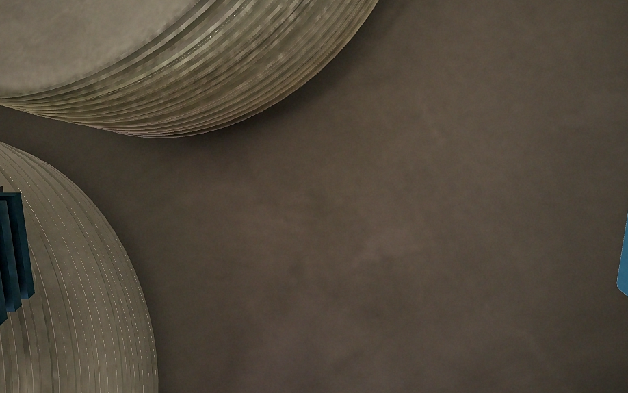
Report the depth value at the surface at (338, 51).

9.4 inches from the camera.

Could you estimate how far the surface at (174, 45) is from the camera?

About 7.0 inches from the camera.

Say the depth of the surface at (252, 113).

Its depth is about 9.9 inches.

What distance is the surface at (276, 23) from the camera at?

Roughly 7.7 inches.

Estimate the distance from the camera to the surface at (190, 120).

Close to 9.6 inches.

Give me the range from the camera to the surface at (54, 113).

Approximately 8.7 inches.

